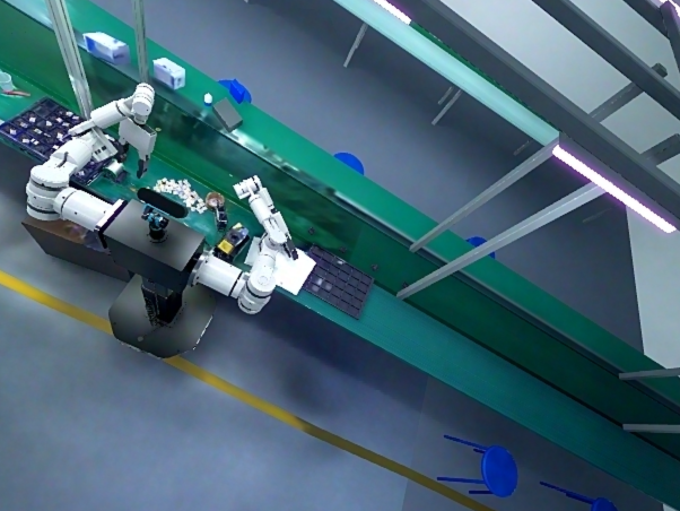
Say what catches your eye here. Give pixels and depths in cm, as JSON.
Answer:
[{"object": "empty tray", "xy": [324, 275], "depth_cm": 210.3}, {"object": "black tray", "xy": [40, 110], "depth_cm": 179.7}]

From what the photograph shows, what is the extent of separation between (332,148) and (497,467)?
297.2 cm

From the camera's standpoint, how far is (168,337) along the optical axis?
2.098 metres

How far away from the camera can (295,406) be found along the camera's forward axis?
245.9cm

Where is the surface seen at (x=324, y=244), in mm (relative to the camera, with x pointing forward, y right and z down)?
(2192, -94, -66)

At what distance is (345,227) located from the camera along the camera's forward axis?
2.302 metres

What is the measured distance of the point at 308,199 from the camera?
2278 mm

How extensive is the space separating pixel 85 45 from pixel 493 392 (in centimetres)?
324.1

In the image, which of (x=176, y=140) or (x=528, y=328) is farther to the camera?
(x=528, y=328)

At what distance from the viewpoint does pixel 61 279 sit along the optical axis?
2.218 meters

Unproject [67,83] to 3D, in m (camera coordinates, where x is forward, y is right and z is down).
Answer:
(1.954, -1.499, -0.947)

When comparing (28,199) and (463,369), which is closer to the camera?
(28,199)

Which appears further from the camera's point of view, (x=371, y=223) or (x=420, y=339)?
(x=371, y=223)

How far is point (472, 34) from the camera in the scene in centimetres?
65.2

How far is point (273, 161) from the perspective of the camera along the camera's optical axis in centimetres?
228.4

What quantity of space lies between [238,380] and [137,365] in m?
0.626

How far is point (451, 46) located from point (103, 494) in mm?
2565

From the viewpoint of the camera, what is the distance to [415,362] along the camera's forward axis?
2.113 meters
